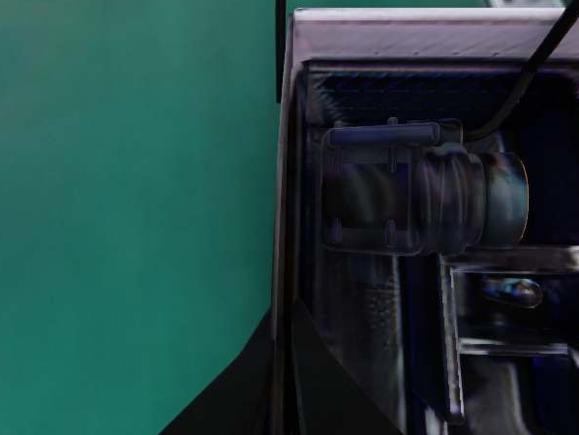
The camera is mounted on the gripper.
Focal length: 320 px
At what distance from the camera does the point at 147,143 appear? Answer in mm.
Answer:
about 170 mm
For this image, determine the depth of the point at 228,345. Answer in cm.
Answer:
about 15.9 cm
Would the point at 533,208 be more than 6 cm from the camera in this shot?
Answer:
yes
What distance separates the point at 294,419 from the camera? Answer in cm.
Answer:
about 8.9 cm
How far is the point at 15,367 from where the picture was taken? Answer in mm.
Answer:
about 159 mm
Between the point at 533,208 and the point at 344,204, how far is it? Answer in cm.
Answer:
about 9.6 cm
